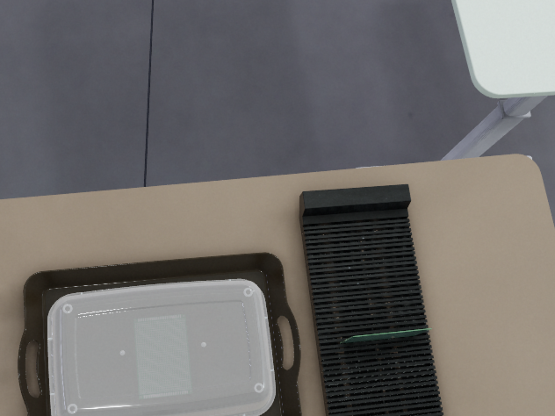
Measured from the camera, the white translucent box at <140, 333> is one hundred four centimetres away.
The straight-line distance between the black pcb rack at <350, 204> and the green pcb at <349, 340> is twenty-two centimetres.
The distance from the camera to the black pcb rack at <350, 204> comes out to one hundred twenty-one centimetres.
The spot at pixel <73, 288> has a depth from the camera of one hundred fifteen centimetres.
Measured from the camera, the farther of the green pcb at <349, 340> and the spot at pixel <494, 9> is the spot at pixel <494, 9>.
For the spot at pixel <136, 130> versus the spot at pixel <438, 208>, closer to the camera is the spot at pixel <438, 208>.
